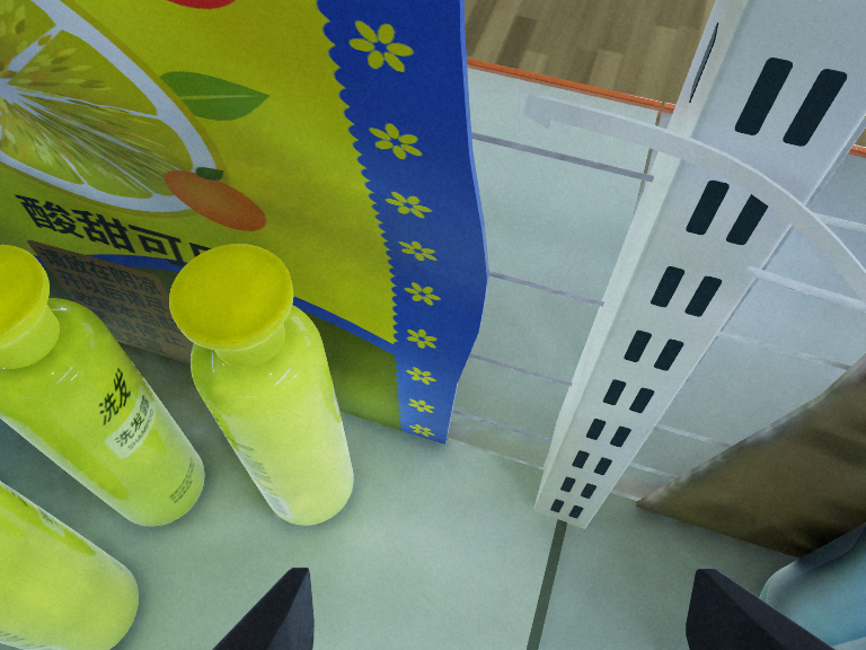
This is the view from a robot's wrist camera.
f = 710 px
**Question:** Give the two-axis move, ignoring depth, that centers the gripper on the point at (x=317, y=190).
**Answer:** 4.9 cm to the left, 3.6 cm up

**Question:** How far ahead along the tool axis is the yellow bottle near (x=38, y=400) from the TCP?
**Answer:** 13.3 cm

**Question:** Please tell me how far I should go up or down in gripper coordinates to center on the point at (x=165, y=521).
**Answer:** 15.7 cm down

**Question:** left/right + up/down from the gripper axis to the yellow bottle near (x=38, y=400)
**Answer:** 15.3 cm to the left, 3.8 cm down

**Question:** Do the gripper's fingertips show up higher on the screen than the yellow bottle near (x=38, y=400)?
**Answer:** no

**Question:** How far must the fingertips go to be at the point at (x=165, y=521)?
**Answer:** 30.7 cm

